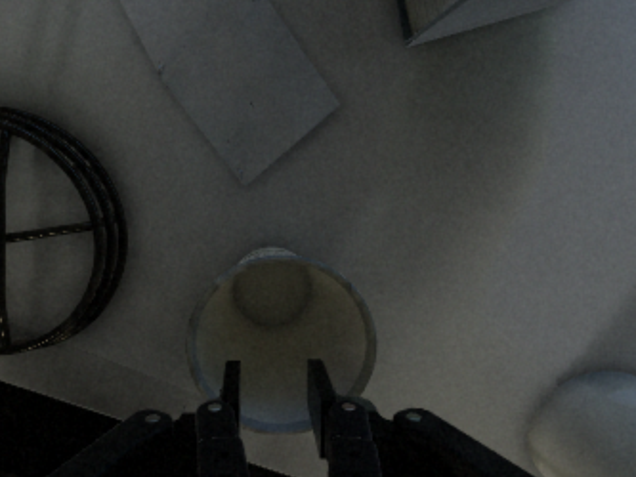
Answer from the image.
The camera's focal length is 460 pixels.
farther object (pixel (x=253, y=82) | pixel (x=503, y=277)):
Pixel (x=503, y=277).
estimated depth of the white napkin at (x=233, y=92):
29.5 centimeters.
pixel (x=182, y=60) vs pixel (x=12, y=455) nearer camera:
Pixel (x=182, y=60).
farther from lens, pixel (x=121, y=373) or pixel (x=16, y=123):
Pixel (x=121, y=373).
